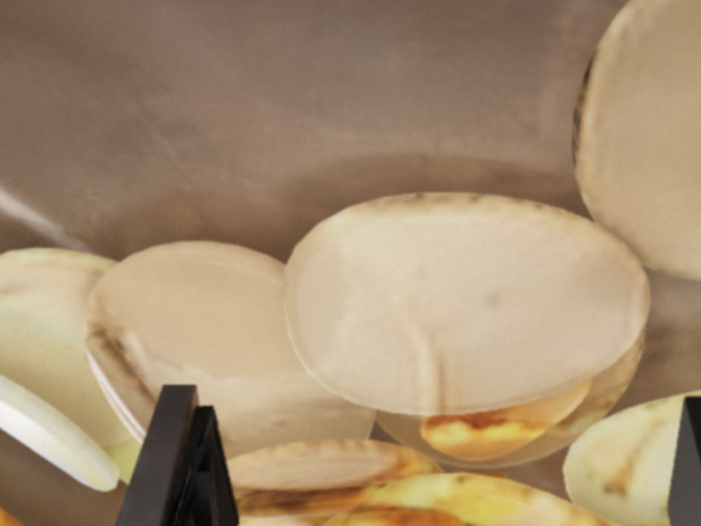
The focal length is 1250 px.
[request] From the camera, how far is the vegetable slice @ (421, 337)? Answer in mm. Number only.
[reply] 169
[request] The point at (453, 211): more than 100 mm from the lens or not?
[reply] yes
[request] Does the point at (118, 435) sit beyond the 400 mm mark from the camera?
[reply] no
